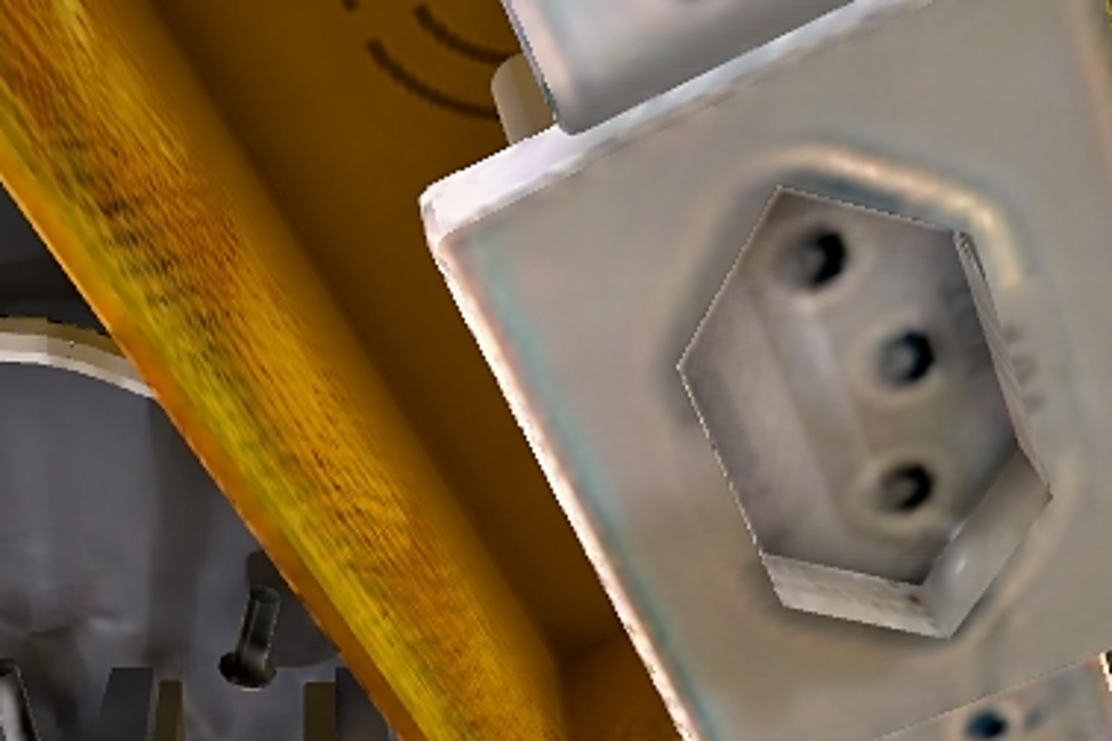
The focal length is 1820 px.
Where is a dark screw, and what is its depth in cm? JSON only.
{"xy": [263, 607], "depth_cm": 17.6}
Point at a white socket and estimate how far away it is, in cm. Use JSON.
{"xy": [686, 245], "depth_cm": 10.2}
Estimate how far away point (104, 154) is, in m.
0.116
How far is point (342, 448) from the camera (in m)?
0.140
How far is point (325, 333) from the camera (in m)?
0.149
